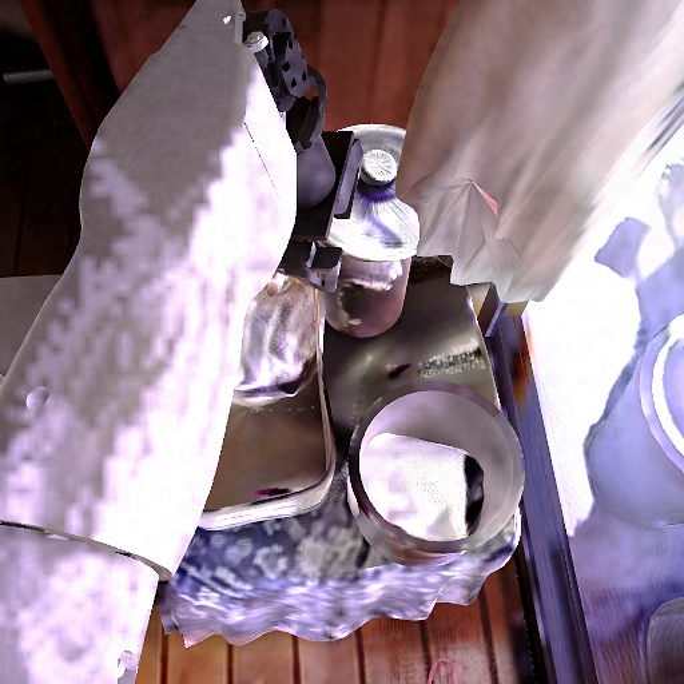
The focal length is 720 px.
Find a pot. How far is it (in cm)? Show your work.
Position in the image: (424, 404)
Edges: (422, 380), (451, 560)
Span in pixels = √((451 − 422)² + (560 − 380)²) = 182 px
Physical span ≈ 20.5 cm
Distance = focal length × physical span ÷ span in pixels = 720 × 20.5 ÷ 182 = 81.1 cm
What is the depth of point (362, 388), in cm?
98.6
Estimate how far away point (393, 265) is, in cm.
87.3
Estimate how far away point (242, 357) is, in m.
0.85
